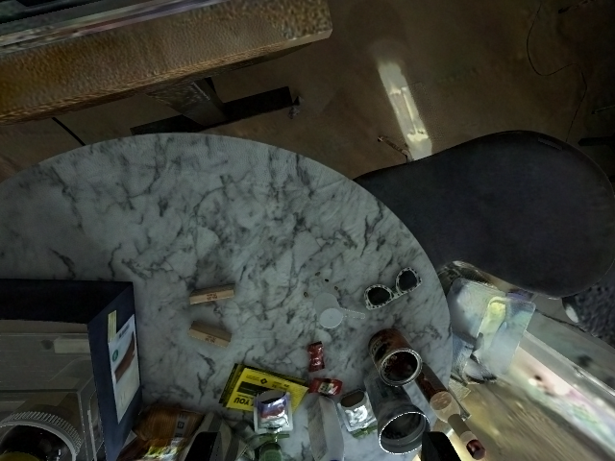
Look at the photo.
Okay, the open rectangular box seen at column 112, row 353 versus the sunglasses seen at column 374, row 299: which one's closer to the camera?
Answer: open rectangular box
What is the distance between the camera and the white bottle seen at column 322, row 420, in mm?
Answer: 504
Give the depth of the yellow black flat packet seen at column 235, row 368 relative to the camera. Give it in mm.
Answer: 513
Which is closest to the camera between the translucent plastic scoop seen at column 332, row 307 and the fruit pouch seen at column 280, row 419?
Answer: translucent plastic scoop
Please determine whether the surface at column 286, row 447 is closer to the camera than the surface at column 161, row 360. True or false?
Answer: False
